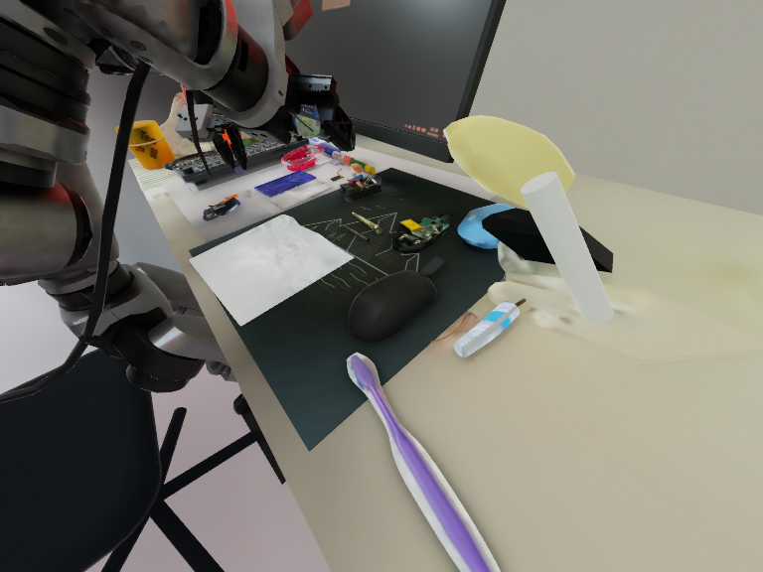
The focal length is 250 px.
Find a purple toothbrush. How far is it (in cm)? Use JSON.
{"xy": [415, 468], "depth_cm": 19.2}
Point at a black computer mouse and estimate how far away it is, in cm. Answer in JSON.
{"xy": [388, 297], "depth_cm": 27.8}
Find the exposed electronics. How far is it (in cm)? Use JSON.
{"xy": [403, 243], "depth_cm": 40.5}
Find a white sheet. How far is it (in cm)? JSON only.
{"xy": [281, 257], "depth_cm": 40.5}
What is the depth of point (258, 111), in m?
0.187
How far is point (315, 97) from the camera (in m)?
0.210
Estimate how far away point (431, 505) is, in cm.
17.7
